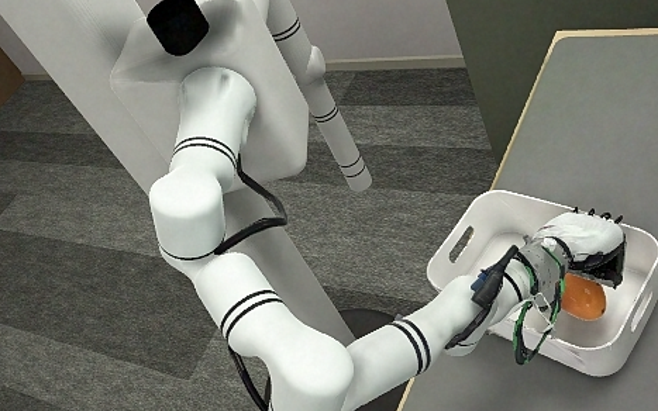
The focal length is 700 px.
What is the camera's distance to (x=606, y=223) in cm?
92.0

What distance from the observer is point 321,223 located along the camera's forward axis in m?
2.470

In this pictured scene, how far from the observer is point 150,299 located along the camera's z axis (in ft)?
8.329

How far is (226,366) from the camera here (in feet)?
7.265

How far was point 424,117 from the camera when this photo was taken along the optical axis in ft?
8.638

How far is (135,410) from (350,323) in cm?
82.9

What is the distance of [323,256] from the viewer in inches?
93.09

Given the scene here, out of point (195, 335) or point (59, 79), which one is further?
point (195, 335)

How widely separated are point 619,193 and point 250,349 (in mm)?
728

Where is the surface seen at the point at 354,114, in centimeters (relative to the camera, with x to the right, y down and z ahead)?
(10.1, -36.7, 279.9)

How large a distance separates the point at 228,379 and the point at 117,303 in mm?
652

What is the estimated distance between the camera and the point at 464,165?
7.877 feet

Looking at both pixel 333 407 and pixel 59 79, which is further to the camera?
pixel 59 79

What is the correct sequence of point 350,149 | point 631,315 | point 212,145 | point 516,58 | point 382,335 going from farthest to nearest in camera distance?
point 516,58
point 350,149
point 631,315
point 212,145
point 382,335

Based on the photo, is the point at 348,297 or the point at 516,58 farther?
the point at 348,297

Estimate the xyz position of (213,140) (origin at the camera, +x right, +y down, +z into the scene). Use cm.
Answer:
(-14.5, -8.2, 86.4)

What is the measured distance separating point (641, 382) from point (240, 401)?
1393mm

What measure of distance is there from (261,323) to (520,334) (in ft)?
1.020

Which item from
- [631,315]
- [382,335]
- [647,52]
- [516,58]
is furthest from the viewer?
[516,58]

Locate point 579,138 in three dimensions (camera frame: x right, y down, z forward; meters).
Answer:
(0.442, -0.119, 1.250)

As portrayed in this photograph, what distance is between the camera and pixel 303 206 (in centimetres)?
256.1

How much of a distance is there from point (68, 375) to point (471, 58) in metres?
1.727

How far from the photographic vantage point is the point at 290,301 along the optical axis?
1442 mm
